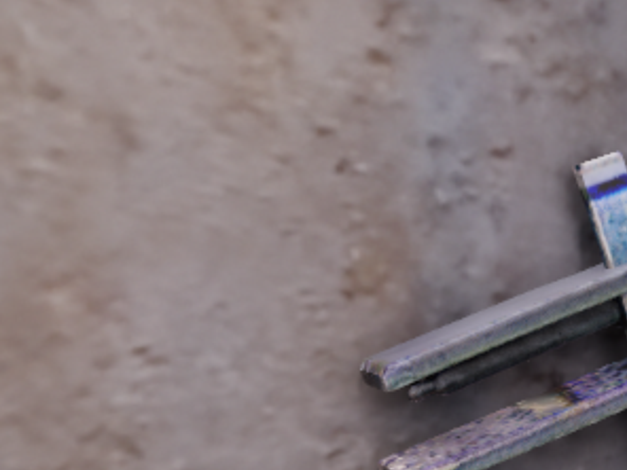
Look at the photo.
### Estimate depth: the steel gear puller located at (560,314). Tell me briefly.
Somewhere near 31.2 centimetres.

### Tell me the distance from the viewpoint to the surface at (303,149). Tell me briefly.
31.0 centimetres or so.

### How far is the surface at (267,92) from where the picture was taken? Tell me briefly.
Maybe 30.5 centimetres.

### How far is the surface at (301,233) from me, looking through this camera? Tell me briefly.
Close to 31.1 centimetres.

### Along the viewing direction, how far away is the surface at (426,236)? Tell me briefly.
Close to 32.3 centimetres.

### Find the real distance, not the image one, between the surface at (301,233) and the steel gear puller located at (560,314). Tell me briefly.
approx 7.7 centimetres

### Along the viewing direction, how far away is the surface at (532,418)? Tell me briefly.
Looks like 31.4 centimetres.

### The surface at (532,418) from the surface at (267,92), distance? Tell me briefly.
Estimated: 11.9 centimetres.

